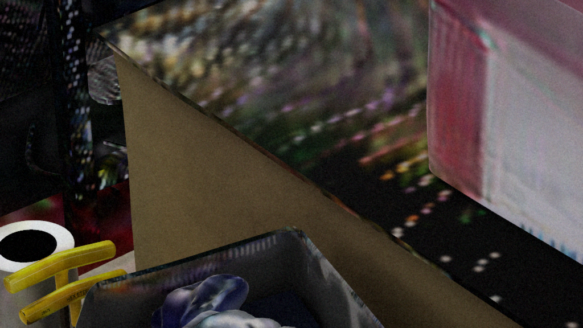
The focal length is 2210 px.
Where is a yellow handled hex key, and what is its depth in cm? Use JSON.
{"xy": [77, 257], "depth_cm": 227.1}
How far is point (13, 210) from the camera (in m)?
4.299
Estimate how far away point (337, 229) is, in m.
2.166
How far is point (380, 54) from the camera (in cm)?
235.6
